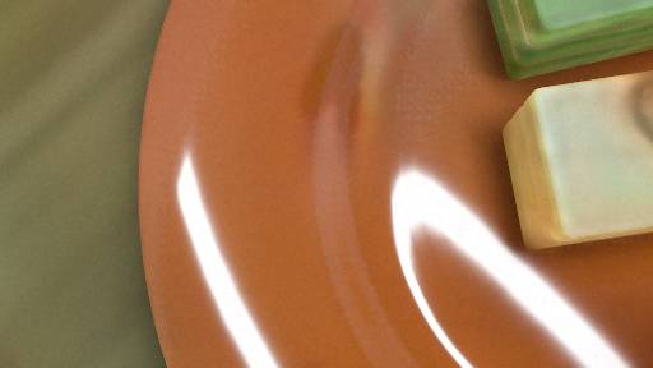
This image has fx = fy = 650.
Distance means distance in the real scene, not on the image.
Q: What's the length of the vector from point 485,279 to point 383,293?
A: approx 2.2cm
Q: Report the depth difference of point 443,68 with respect to point 580,123.
A: Something like 3.2cm.
Q: What depth would a depth sensor at the camera report for point 485,279?
A: It's roughly 13.6cm from the lens.
